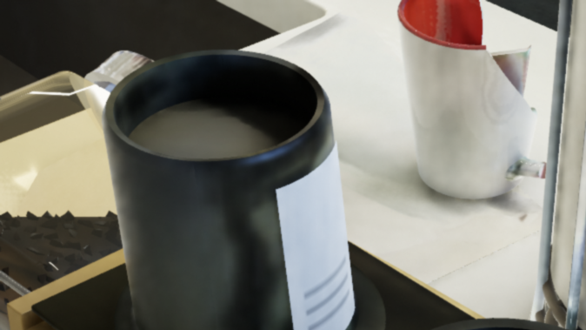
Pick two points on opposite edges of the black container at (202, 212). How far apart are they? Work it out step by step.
Actual span ≈ 6.5 cm
Edges: (123, 253), (342, 194)
Span in the image = √((342 - 123)² + (253 - 194)²) = 227 px
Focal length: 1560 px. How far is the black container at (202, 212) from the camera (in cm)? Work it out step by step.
Distance = focal length · actual span / span in the image = 1560 · 6.5 / 227 = 44.7 cm
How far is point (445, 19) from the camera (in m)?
0.912
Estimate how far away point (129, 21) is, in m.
1.357
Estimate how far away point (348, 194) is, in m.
0.905
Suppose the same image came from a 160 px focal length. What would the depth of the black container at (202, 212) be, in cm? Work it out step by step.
Distance = focal length · actual span / span in the image = 160 · 6.5 / 227 = 4.6 cm
